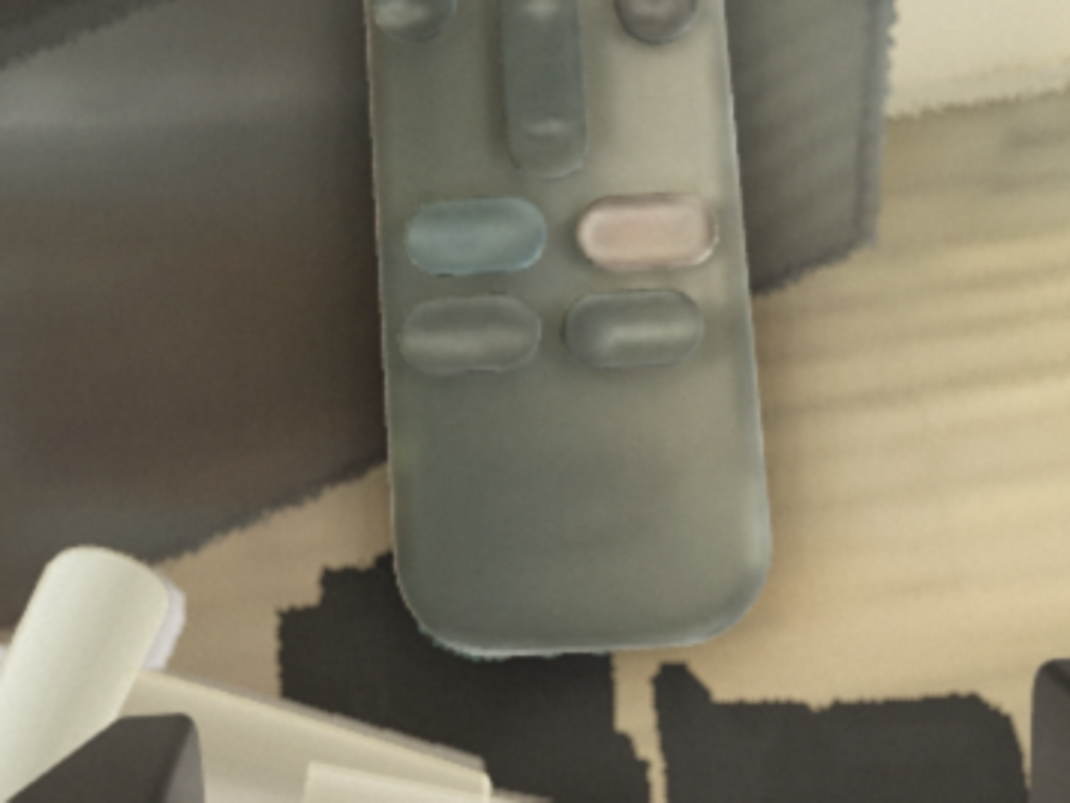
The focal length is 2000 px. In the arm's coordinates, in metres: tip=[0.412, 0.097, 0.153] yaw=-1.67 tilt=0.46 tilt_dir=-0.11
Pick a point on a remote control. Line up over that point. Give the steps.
Remote control: pixel (593, 7)
Going straight down, the gripper lands at: (539, 728)
Gap right in the image ~ 0.009 m
Gap up in the image ~ 0.067 m
Image right, in the arm's axes = (cos(yaw), sin(yaw)) = (cos(-1.67), sin(-1.67)) = (-0.099, -0.995)
Image up, in the arm's axes = (-sin(yaw), cos(yaw)) = (0.995, -0.099)
Move = gap right * image right + gap up * image up = 0.009 * (-0.099, -0.995) + 0.067 * (0.995, -0.099) = (0.066, -0.016) m
New position = tip + move = (0.412, 0.097) + (0.066, -0.016) = (0.478, 0.081) m
Distance to move = sqrt(0.066**2 + (-0.016)**2) = 0.068 m
Lined up before the move (within 0.02 m)? 0.068 >= 0.02, so no
